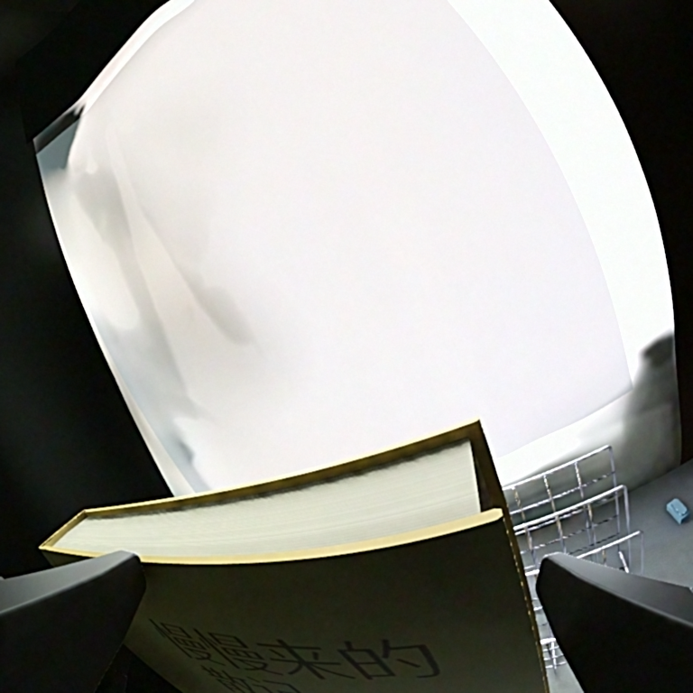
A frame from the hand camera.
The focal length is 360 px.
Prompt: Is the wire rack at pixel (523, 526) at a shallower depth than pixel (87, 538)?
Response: Nope

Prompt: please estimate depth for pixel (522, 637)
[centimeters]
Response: 4.5

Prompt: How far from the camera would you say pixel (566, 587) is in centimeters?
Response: 4.9

